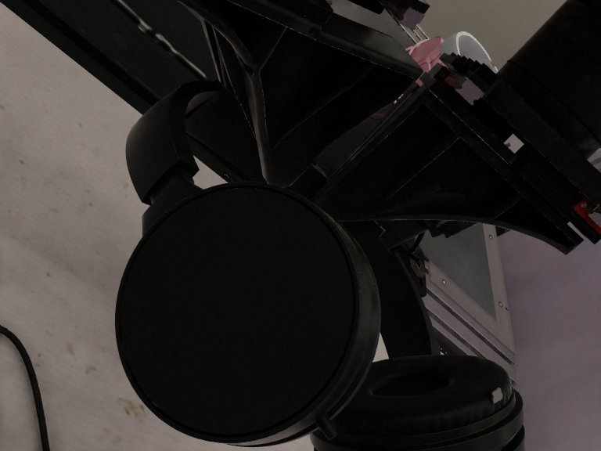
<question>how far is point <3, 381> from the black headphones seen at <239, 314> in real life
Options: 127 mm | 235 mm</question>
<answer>235 mm</answer>
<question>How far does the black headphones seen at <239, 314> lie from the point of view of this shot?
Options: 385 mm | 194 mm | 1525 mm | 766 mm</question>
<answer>194 mm</answer>
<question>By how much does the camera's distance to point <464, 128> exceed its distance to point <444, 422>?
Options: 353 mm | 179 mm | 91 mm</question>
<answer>91 mm</answer>
